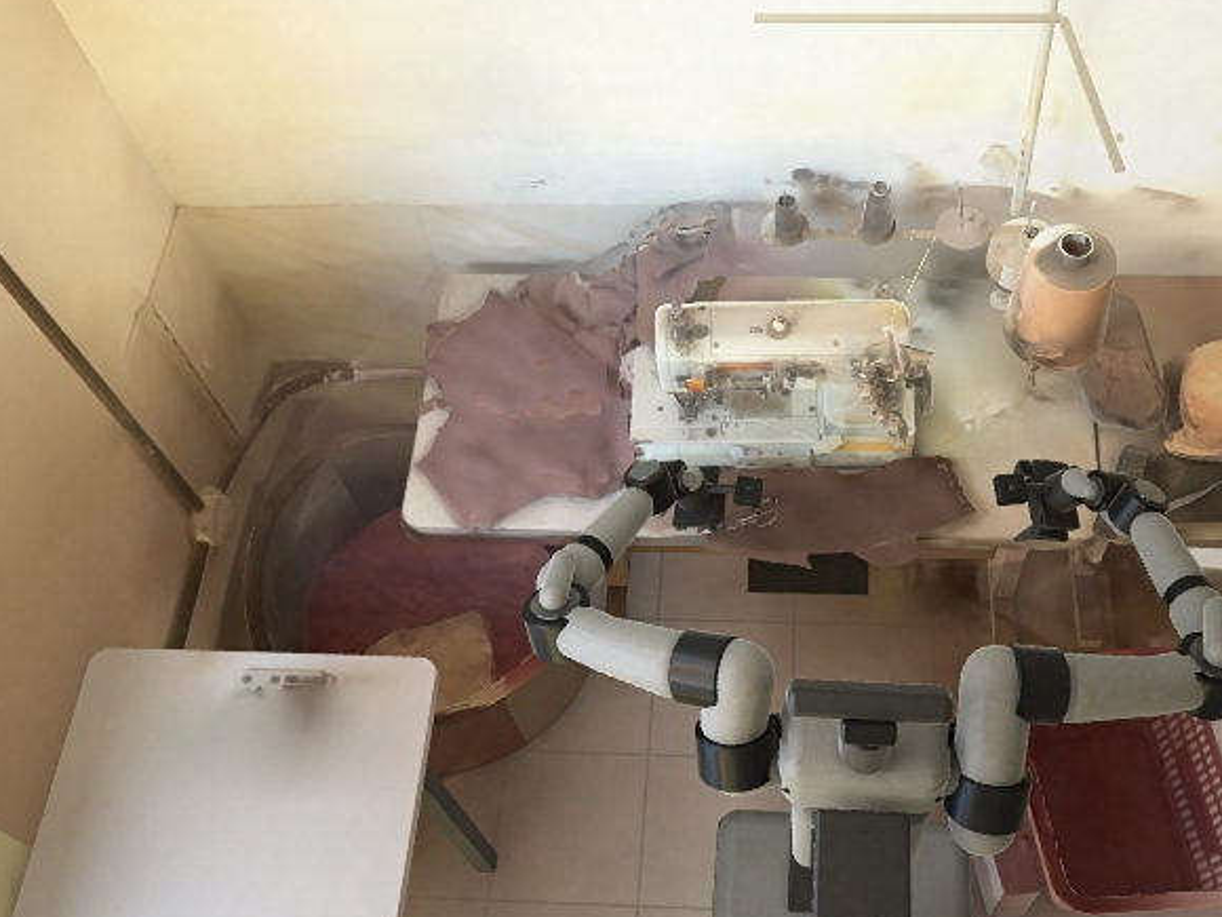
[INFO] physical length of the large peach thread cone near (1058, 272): 0.23 m
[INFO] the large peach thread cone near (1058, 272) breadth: 0.15 m
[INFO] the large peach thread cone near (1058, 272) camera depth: 2.01 m
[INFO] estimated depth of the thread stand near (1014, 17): 1.91 m
